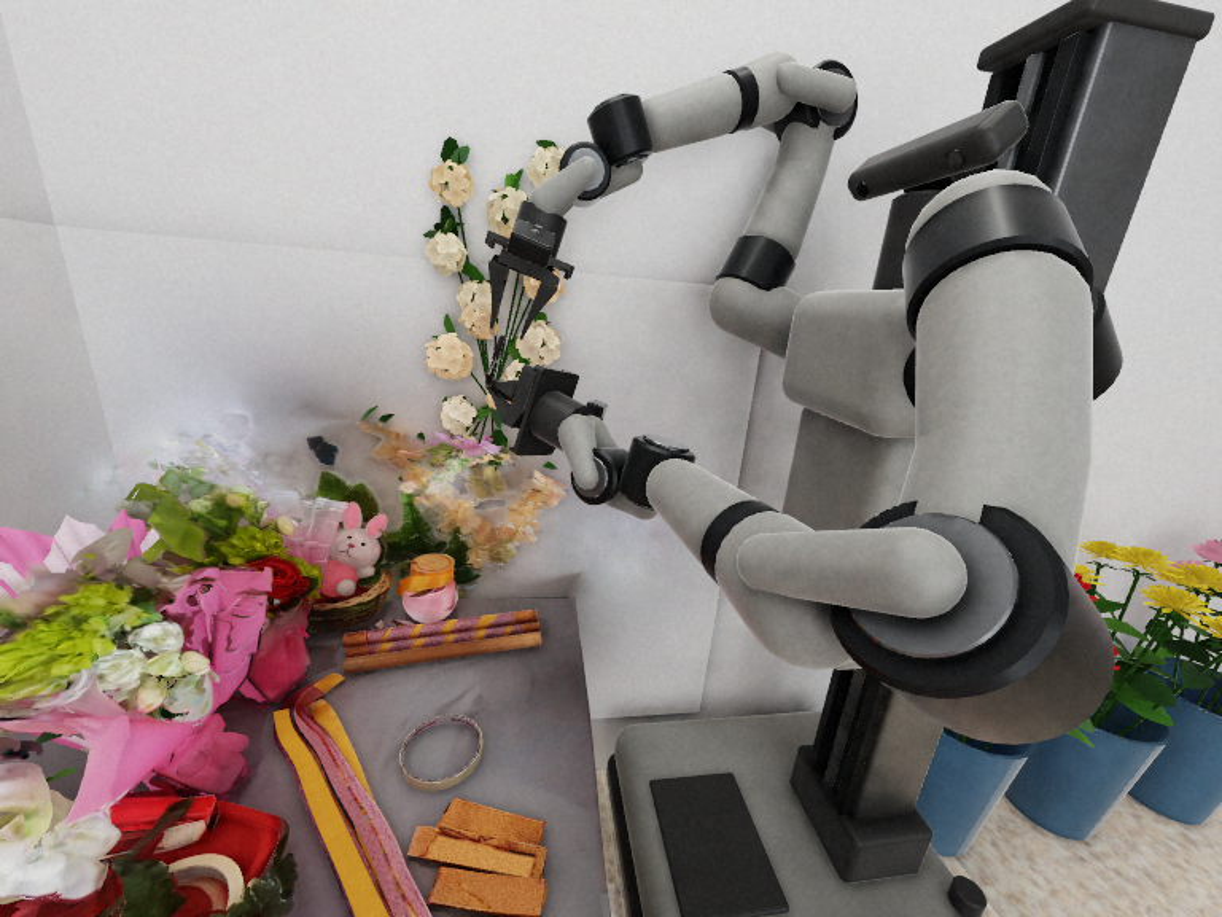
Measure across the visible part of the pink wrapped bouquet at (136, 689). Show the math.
Real size ≈ 22.2 cm
Opposite edges: (136, 518), (136, 784)
Apparent size = 784 - 518 = 266 px
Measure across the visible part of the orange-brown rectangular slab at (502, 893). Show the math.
Real size ≈ 8.7 cm
Opposite edges: (434, 885), (542, 898)
Apparent size = sqrt((542 - 434)^2 + (898 - 885)^2) = 109 px
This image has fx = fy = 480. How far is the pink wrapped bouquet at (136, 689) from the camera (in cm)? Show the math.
Depth = focal length * real size / apparent size = 480 * 22.2 / 266 = 40.1 cm
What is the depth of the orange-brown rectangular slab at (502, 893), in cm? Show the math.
Depth = focal length * real size / apparent size = 480 * 8.7 / 109 = 38.3 cm
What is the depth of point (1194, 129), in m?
0.781
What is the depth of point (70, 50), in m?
0.552
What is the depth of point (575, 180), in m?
0.515
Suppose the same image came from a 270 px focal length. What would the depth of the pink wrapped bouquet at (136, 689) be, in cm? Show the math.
Depth = focal length * real size / apparent size = 270 * 22.2 / 266 = 22.5 cm
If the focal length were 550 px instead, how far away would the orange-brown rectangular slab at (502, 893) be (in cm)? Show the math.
Depth = focal length * real size / apparent size = 550 * 8.7 / 109 = 43.9 cm
